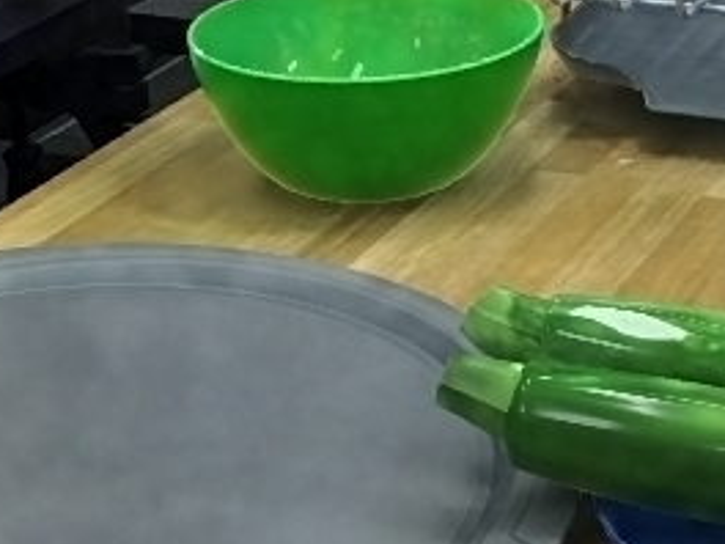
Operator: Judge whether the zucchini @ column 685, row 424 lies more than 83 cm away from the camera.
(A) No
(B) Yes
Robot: A
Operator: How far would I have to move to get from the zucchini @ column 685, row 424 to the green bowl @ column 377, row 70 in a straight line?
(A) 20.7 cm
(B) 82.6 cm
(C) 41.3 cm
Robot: C
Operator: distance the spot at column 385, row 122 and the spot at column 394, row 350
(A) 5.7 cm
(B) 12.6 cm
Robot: B
